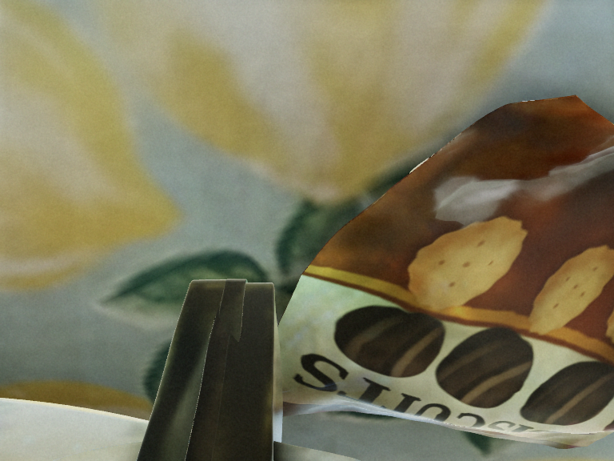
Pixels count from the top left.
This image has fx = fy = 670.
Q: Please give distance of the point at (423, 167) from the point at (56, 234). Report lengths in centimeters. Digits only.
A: 7.8
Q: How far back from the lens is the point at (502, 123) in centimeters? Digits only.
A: 8.1
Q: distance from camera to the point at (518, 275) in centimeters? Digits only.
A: 10.9
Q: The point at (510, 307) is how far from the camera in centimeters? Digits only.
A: 11.2
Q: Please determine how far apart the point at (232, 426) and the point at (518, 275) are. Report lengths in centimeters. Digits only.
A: 6.5
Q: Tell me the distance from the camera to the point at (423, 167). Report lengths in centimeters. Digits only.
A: 8.4
